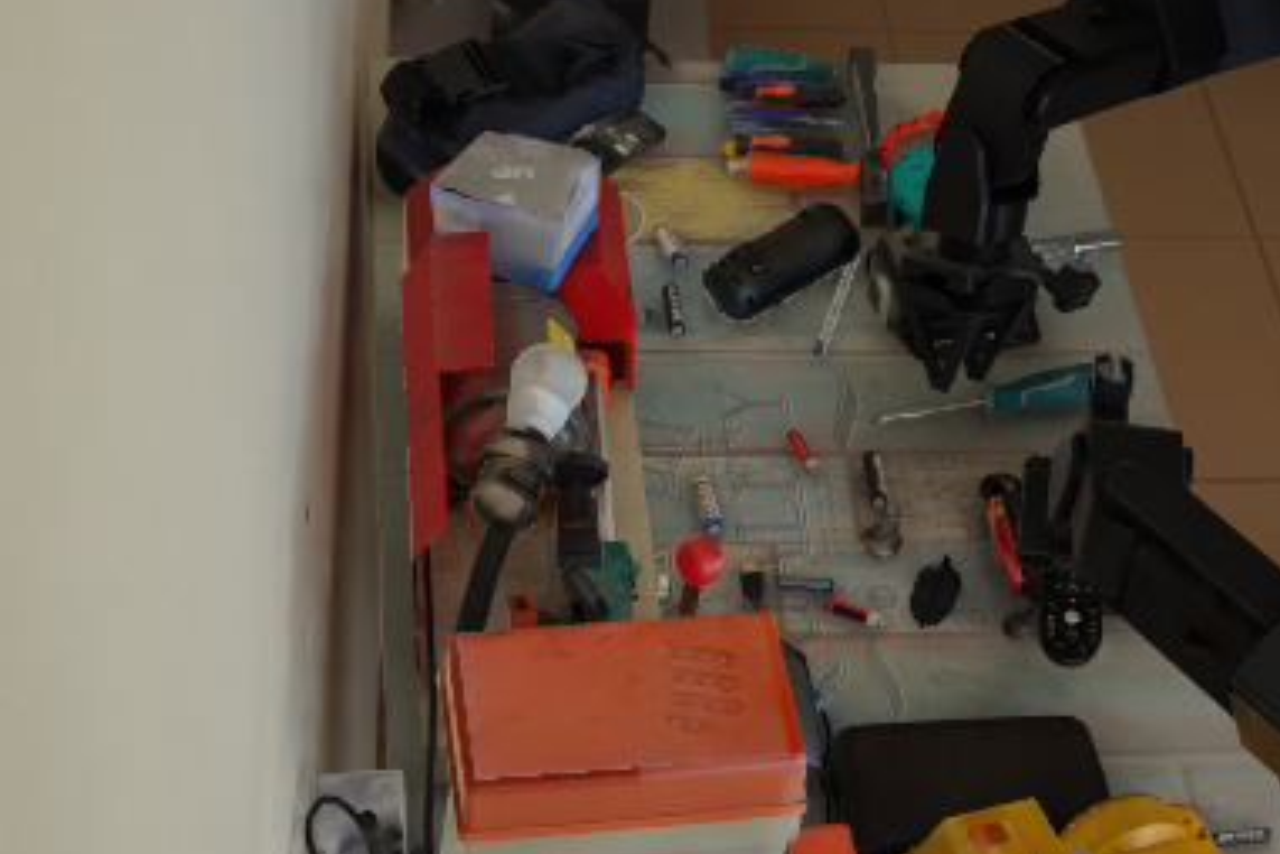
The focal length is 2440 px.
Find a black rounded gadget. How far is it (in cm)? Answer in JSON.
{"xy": [767, 263], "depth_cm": 197.4}
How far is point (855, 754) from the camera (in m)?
1.686
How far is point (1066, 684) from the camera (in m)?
1.791
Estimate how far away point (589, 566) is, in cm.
165.7
